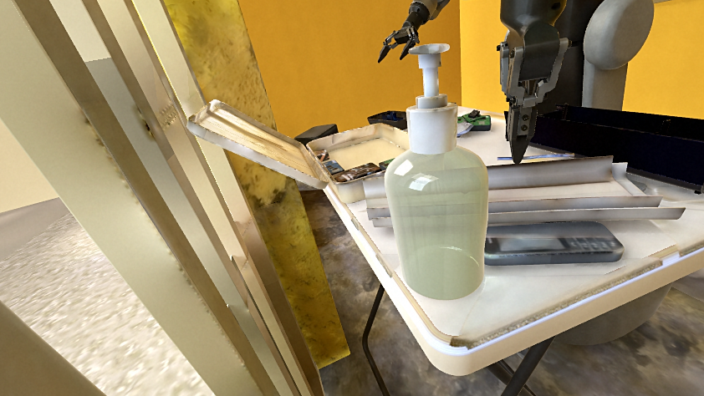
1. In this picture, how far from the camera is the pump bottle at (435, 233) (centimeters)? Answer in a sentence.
Judging by eye, the pump bottle at (435, 233) is 20.6 cm from the camera.
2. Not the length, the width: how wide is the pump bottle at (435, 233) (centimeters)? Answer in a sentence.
From the image, the width of the pump bottle at (435, 233) is estimated at 7.1 cm.
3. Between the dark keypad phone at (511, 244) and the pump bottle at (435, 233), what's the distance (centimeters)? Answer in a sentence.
A string stretched from the dark keypad phone at (511, 244) to the pump bottle at (435, 233) would measure 11.8 cm.
